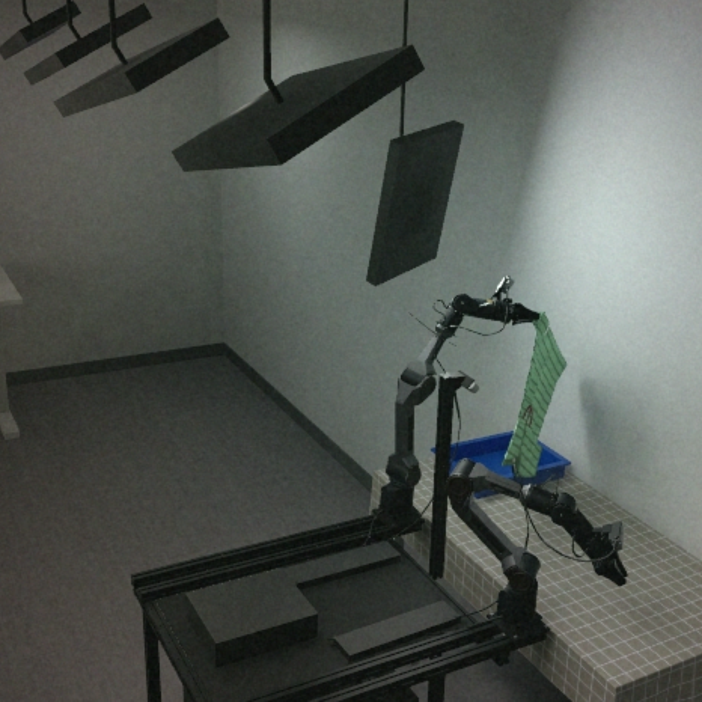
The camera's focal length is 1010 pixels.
Ignore everything else; how wide is the dark grey box at pixel (243, 633)? Answer: 0.27 m
So how far away from us is the dark grey box at pixel (243, 633) in this picture? Answer: 2.38 m
